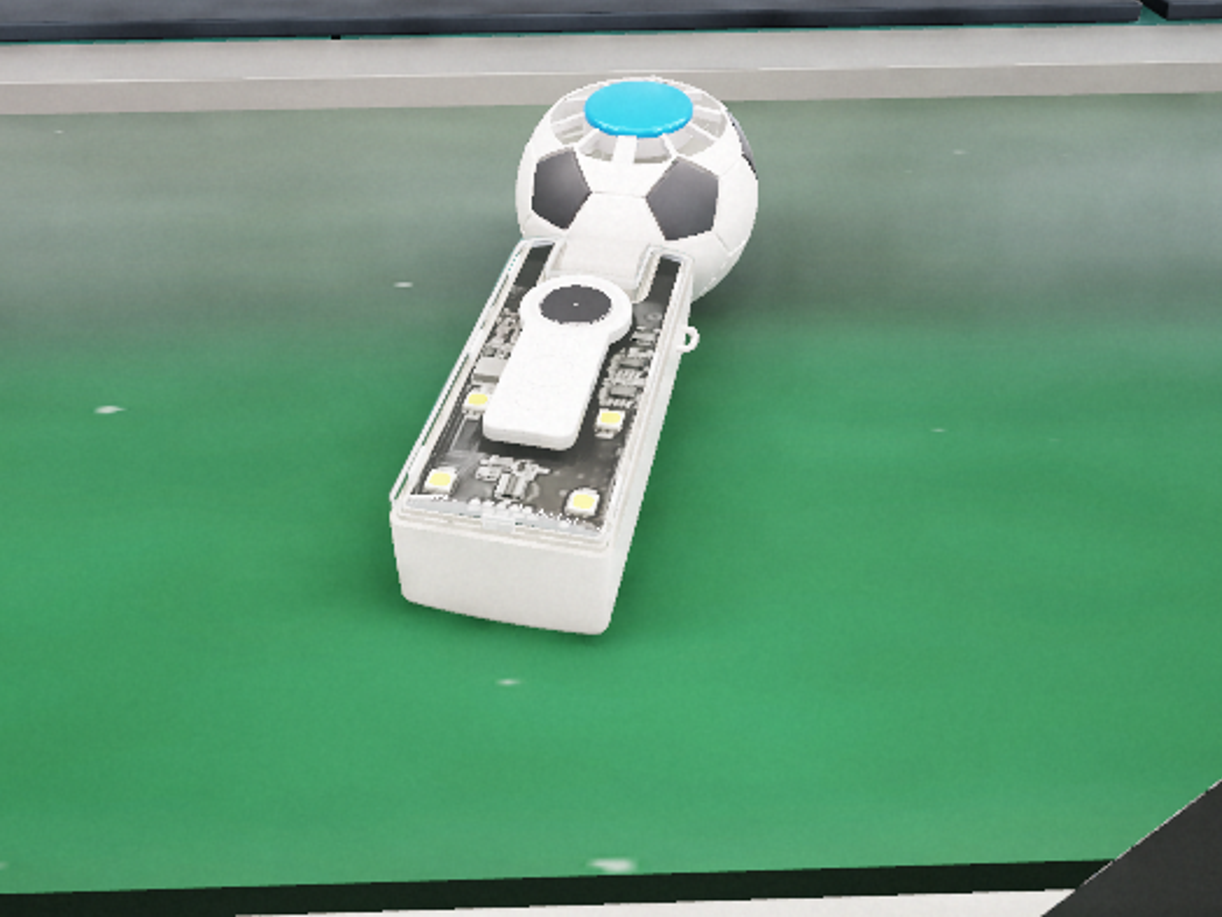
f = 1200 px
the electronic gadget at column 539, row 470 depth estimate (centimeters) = 22.1
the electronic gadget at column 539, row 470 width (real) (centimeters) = 4.5
